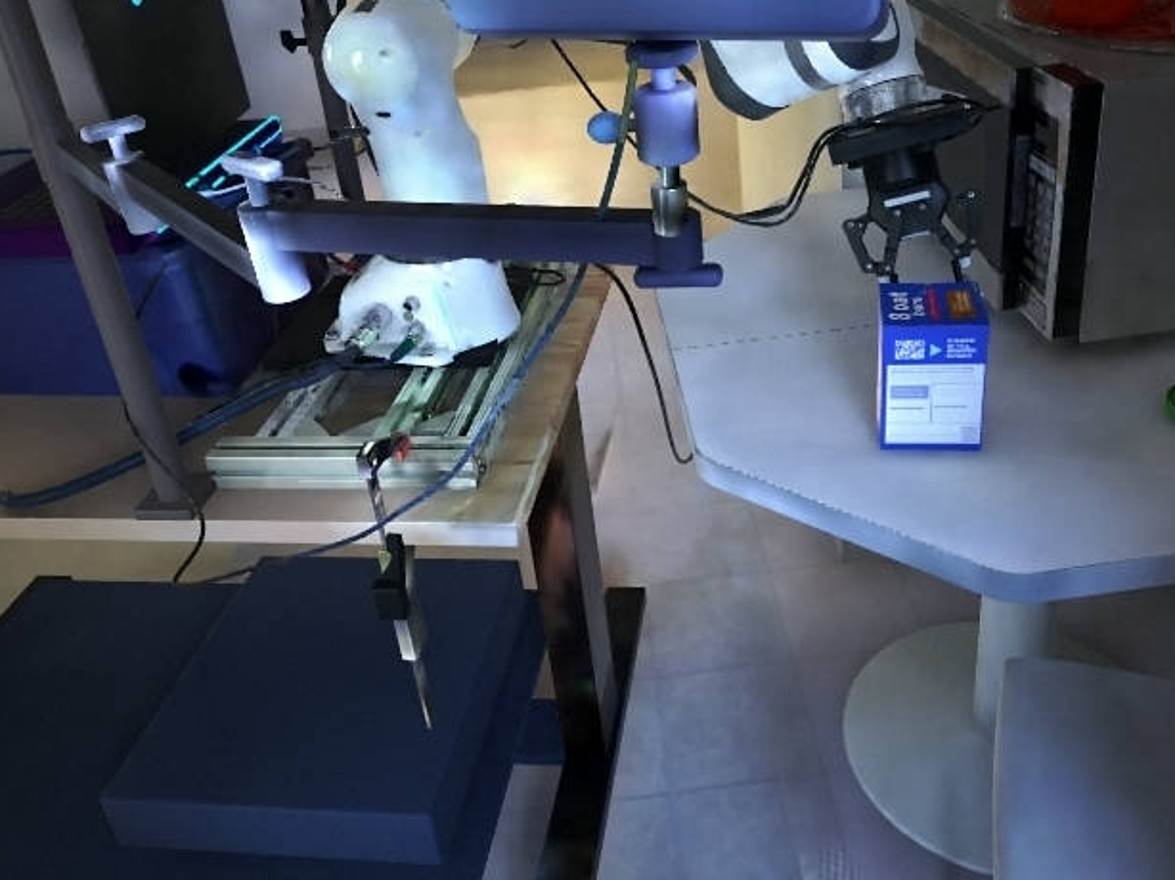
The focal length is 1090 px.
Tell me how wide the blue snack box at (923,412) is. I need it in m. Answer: The blue snack box at (923,412): about 0.097 m.
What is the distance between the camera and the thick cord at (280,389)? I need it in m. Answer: It's roughly 1.130 m from the lens.
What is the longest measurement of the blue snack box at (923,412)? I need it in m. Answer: Probably 0.160 m.
